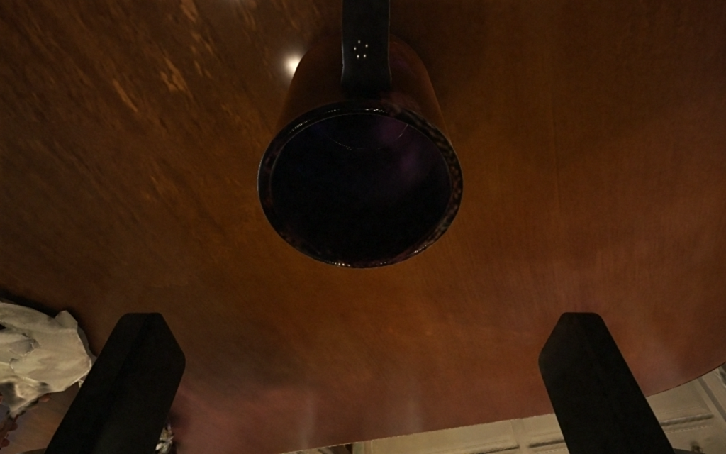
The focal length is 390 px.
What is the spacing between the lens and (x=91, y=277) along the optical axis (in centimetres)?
33.4

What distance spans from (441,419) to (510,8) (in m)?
0.479

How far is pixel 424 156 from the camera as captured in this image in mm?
211

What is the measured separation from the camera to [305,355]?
41.3 centimetres

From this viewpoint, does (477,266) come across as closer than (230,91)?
No

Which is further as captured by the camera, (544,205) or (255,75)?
(544,205)

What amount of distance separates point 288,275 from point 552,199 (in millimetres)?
213

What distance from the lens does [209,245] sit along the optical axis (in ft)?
1.012

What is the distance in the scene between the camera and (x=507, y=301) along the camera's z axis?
353 millimetres

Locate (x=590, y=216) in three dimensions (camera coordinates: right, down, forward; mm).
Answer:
(166, -8, 288)

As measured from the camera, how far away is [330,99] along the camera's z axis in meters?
0.138

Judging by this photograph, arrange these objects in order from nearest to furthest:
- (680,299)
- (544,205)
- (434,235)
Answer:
(434,235), (544,205), (680,299)

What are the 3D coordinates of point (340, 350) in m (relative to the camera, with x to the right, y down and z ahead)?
(-0.023, 0.127, 0.406)

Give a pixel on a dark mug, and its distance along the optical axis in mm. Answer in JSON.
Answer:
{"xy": [338, 146], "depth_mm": 247}

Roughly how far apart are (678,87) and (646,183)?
0.221 ft

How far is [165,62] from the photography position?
0.713 ft

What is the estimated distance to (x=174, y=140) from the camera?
249mm

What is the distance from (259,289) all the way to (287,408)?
23.1cm
